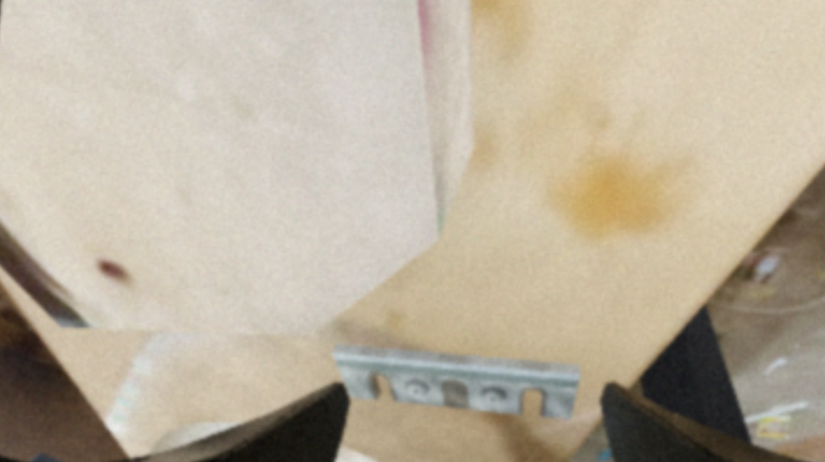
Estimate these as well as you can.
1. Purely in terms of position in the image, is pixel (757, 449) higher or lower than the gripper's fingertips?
Lower
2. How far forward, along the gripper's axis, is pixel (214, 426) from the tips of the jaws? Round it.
2 centimetres
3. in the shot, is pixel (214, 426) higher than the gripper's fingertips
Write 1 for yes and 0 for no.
0
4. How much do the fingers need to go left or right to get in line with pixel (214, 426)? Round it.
Left by 12 centimetres
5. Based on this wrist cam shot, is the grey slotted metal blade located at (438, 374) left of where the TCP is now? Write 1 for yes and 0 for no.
1
